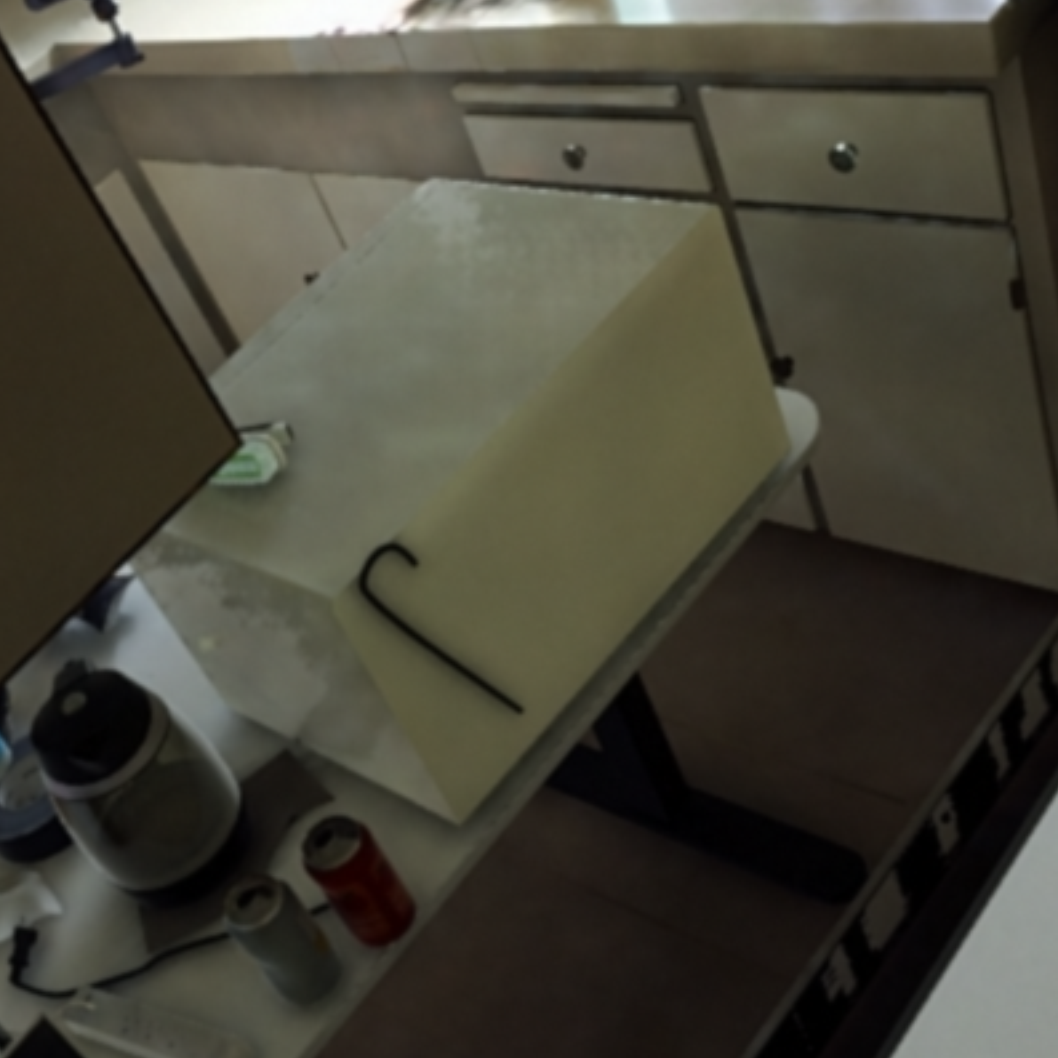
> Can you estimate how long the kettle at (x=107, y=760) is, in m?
about 0.24 metres
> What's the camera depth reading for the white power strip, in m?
about 1.40 metres
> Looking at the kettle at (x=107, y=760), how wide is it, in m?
about 0.15 metres
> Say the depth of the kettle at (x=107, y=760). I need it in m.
about 1.42 metres
